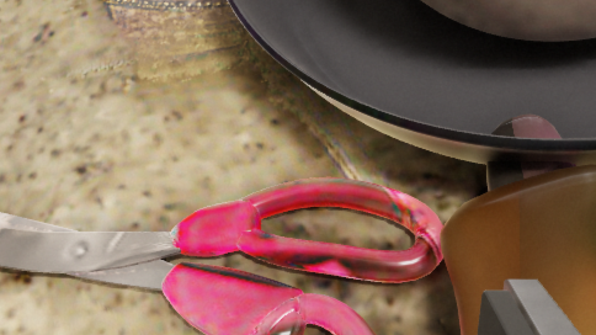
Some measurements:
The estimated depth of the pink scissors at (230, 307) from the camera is 26.9 cm.
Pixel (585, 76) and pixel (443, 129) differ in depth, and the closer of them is pixel (443, 129).
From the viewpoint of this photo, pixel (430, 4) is 29.9 cm away.
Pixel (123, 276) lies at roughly 28.8 cm from the camera.
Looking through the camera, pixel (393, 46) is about 32.4 cm away.
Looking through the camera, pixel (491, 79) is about 30.7 cm away.
